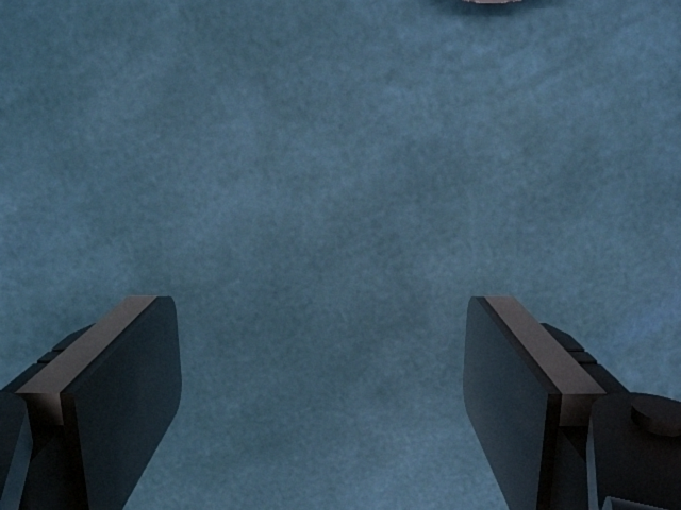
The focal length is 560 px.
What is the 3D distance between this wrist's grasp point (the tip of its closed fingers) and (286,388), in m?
0.07

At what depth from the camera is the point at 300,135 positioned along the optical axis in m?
0.15

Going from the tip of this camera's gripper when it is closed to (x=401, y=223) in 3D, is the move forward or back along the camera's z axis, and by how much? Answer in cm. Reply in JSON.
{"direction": "forward", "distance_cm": 5.5}

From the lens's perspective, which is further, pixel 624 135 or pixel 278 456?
pixel 278 456

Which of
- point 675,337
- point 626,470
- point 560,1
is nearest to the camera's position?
point 626,470

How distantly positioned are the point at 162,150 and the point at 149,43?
2.6 centimetres

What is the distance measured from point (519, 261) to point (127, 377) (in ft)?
0.37

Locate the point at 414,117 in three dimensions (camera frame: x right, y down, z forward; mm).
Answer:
(19, -36, 145)

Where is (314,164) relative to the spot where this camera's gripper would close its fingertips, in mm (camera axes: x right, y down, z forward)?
(-4, -41, 50)

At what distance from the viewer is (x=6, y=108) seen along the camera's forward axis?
0.14 metres

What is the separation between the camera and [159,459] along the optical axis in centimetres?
17.0

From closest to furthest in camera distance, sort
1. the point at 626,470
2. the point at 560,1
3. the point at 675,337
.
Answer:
the point at 626,470
the point at 560,1
the point at 675,337

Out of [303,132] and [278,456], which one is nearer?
[303,132]

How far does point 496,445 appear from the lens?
0.08m

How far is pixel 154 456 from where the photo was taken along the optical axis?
0.556ft

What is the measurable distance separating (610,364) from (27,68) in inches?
6.99

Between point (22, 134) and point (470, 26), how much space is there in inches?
4.64

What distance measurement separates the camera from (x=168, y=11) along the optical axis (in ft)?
0.45

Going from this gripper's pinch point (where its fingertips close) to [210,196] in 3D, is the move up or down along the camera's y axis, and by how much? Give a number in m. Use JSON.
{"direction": "up", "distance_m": 0.033}

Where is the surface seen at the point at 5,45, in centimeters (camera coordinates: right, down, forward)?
(-8.3, -5.2, 14.0)

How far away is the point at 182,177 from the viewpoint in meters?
0.15

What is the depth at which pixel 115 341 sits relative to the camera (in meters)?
0.08

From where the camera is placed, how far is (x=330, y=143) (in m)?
0.15

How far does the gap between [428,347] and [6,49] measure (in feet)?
0.45

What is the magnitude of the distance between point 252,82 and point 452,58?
0.167 feet

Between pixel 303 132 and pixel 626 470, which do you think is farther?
pixel 303 132

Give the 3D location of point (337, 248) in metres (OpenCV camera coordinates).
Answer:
(-0.001, -0.002, 0.153)
